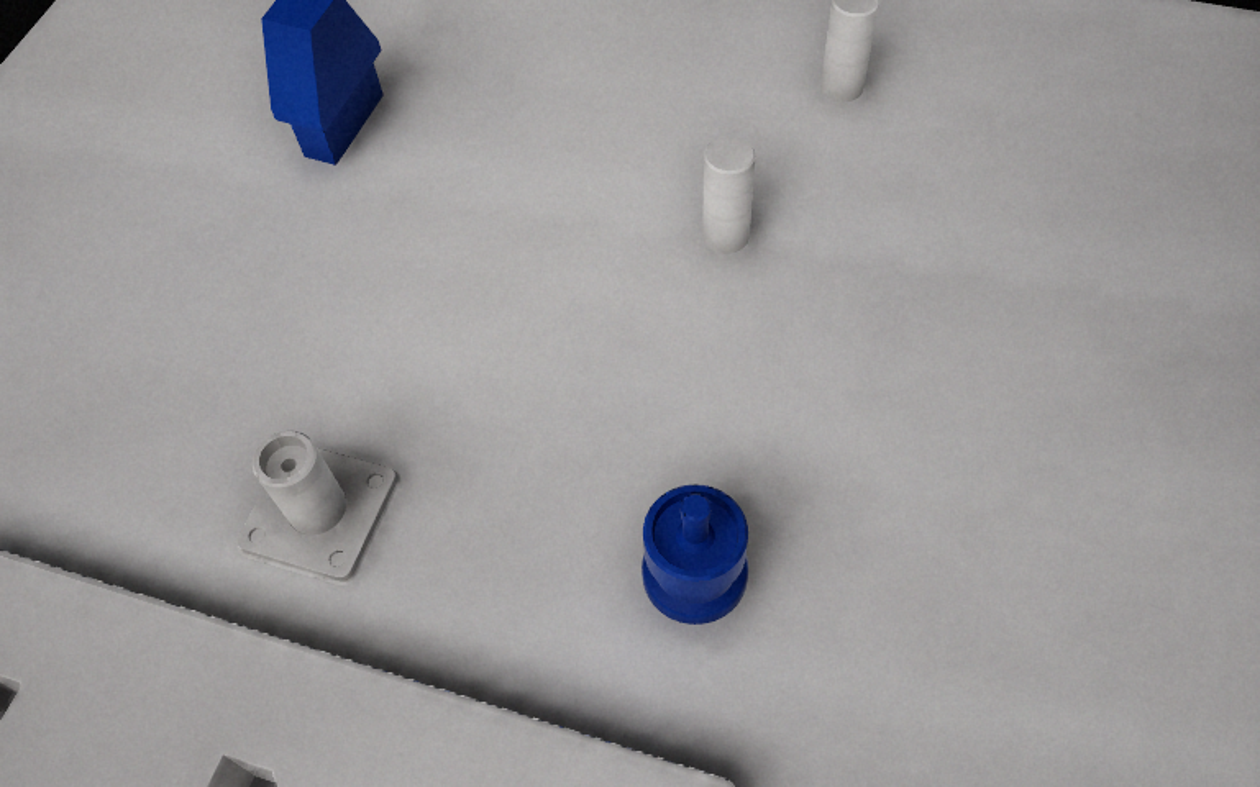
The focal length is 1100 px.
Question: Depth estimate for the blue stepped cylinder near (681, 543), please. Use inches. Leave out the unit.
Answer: 5

